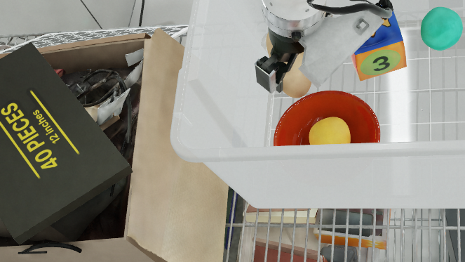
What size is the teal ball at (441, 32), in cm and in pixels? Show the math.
True span ≈ 6.7 cm
Opposite edges: (441, 7), (441, 50)
Span in pixels = 50 - 7 = 43 px
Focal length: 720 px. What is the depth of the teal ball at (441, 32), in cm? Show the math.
Distance = focal length · true span / span in pixels = 720 · 6.7 / 43 = 112.2 cm
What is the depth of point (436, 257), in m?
1.744
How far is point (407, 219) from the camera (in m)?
1.671
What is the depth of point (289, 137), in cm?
112.3
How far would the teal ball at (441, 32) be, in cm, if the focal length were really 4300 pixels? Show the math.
Distance = focal length · true span / span in pixels = 4300 · 6.7 / 43 = 670.0 cm
